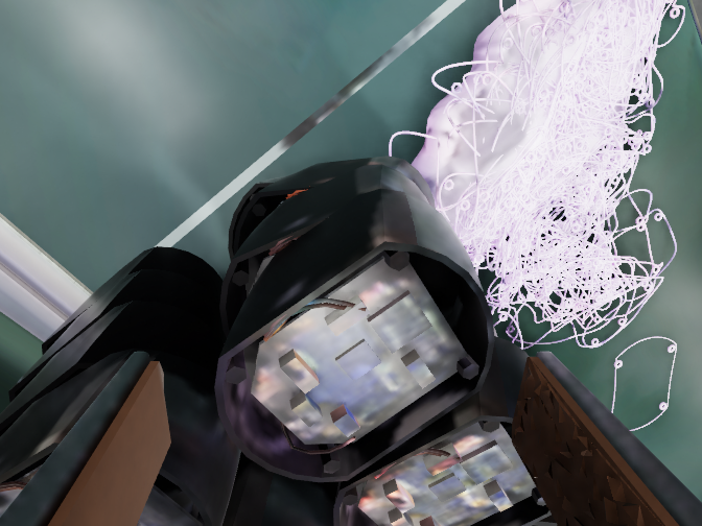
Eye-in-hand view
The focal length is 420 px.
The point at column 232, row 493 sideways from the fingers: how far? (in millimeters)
left: 36 mm
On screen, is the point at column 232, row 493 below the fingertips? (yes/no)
yes
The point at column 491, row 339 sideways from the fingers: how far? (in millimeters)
right: 45 mm
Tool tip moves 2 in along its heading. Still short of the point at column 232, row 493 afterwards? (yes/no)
no
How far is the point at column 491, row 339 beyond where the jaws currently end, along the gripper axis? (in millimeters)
approximately 23 mm
